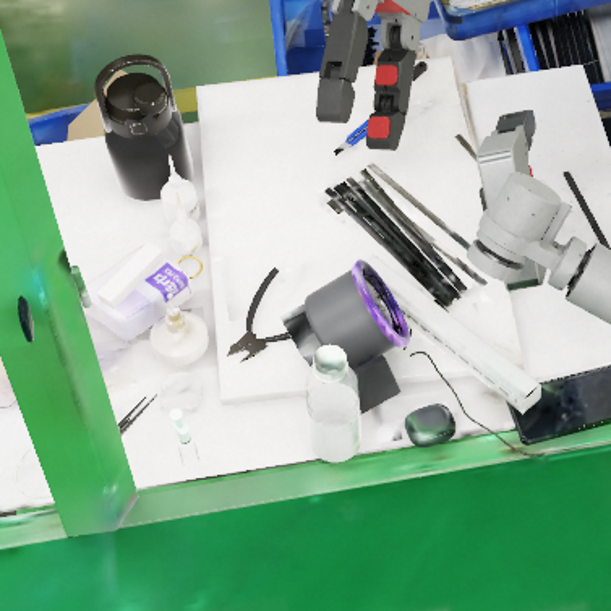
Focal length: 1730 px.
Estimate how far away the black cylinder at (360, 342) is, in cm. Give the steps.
Real size ≈ 16.9 cm
Edges: (321, 288), (397, 393)
Size in the image = √((397 - 321)² + (393 - 288)²) = 130 px
Depth = focal length · real size / size in the image = 1730 · 16.9 / 130 = 224.9 cm
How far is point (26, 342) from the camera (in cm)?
177.0
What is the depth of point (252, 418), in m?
2.174
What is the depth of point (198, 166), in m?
2.440
